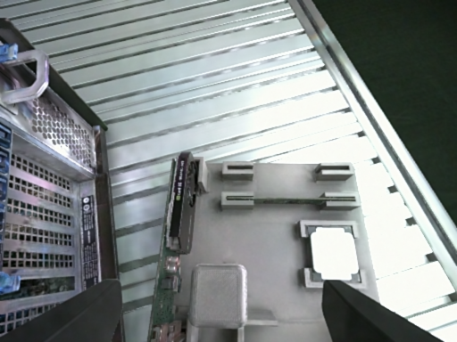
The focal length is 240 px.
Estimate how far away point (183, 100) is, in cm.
34.7
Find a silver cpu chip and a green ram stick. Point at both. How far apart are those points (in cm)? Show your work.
Silver cpu chip: pixel (337, 251), depth ~ 24.0 cm
Green ram stick: pixel (321, 200), depth ~ 25.3 cm
Offset in the image plane ~ 5.1 cm
Depth offset = 25.3 - 24.0 = 1.3 cm
Distance = sqrt(offset in the image plane**2 + depth offset**2) = sqrt(5.1**2 + 1.3**2) = 5.3 cm
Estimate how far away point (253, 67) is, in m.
0.36
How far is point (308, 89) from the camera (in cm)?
34.5
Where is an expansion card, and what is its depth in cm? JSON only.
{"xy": [178, 212], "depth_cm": 19.9}
